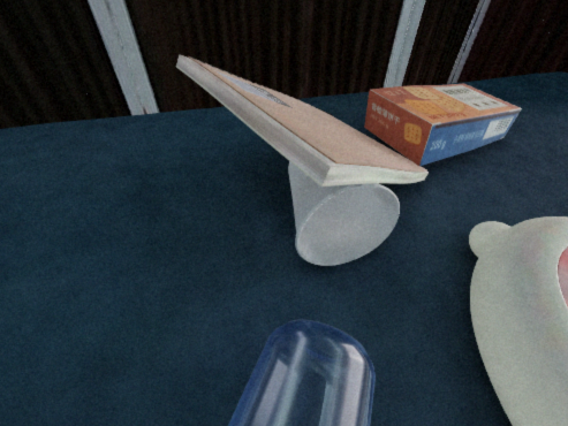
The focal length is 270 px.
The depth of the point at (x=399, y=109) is 253 millimeters.
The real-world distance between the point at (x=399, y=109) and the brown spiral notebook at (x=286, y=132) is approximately 185 millimeters.
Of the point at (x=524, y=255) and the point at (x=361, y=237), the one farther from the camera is the point at (x=361, y=237).
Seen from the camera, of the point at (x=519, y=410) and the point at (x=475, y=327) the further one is the point at (x=475, y=327).
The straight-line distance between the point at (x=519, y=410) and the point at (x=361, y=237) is 126 millimeters.
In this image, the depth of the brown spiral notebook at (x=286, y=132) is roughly 131 millimeters.
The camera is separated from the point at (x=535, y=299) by 131 millimeters.
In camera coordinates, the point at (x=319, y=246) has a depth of 212 millimeters.
